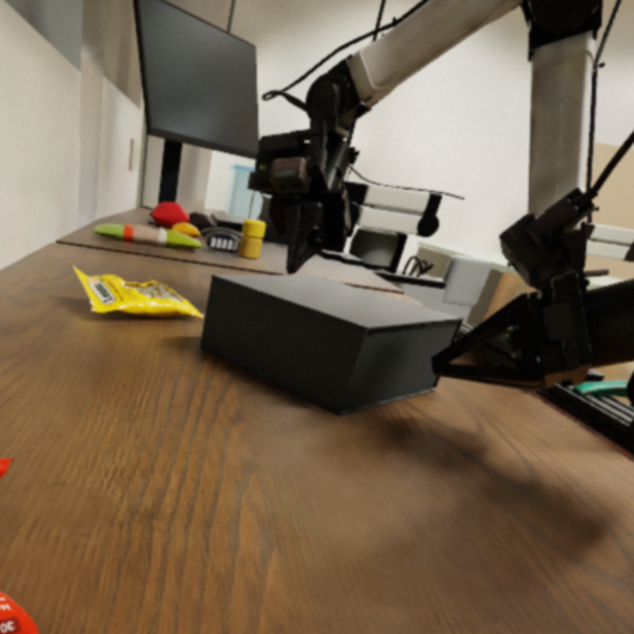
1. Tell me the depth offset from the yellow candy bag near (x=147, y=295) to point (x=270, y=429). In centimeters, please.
-26.0 centimeters
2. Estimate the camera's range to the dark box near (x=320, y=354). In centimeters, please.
51.1 centimeters
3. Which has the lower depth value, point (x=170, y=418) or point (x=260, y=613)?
point (x=260, y=613)
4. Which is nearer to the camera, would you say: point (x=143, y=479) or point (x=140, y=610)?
point (x=140, y=610)
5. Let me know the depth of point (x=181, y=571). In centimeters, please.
23.1 centimeters
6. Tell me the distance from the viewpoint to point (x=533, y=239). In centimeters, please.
48.1 centimeters
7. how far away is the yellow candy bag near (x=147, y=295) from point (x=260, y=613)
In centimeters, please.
54.0 centimeters
